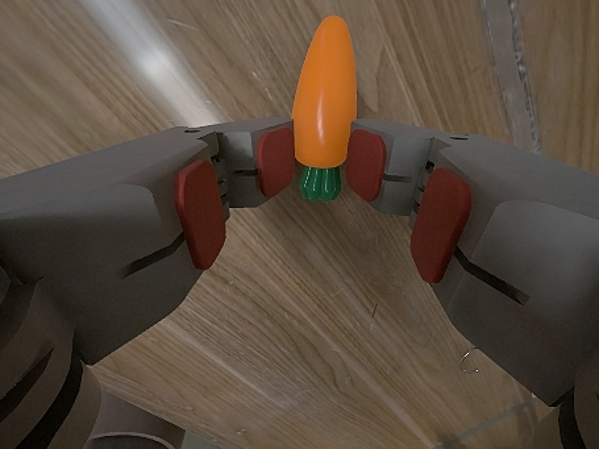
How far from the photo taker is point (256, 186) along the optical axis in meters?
0.11

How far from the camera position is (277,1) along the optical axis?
137 millimetres

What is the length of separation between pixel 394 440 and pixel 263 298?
37.3 centimetres

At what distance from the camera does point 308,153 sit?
12.3 cm

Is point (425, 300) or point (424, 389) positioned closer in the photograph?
point (425, 300)

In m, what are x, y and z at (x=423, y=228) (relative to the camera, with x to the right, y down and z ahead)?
(0.037, 0.001, 0.070)

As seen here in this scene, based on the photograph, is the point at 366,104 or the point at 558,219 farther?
the point at 366,104

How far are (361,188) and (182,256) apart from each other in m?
0.08

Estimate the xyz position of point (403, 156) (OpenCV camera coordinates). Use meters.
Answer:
(0.041, -0.027, 0.091)

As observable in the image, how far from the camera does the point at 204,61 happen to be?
145mm

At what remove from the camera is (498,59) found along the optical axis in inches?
6.51

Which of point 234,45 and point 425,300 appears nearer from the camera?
point 234,45

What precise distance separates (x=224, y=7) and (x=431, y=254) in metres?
0.17

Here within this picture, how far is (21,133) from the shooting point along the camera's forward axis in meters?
0.15

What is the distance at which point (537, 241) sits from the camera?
0.131 feet

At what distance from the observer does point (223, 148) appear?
0.10 metres

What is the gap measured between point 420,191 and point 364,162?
30 mm

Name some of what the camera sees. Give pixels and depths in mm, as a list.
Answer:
- orange toy carrot (327, 121): 114 mm
